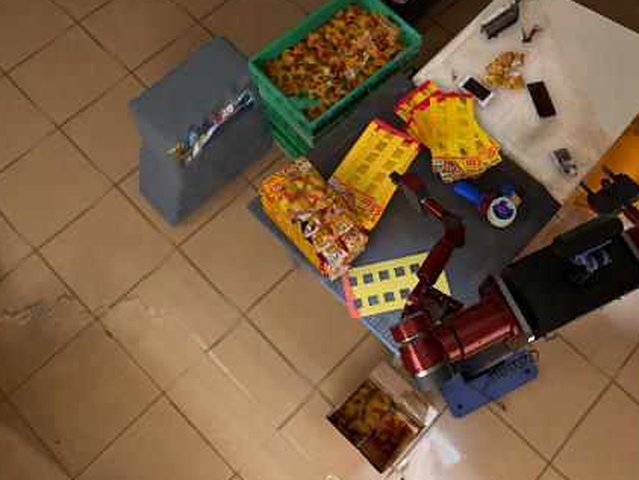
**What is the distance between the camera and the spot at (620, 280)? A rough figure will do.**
~5 ft

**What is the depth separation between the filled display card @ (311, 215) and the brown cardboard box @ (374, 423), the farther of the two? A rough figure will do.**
~2 ft

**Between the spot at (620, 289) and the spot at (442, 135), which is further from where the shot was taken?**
The spot at (442, 135)

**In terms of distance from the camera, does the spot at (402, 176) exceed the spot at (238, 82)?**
No

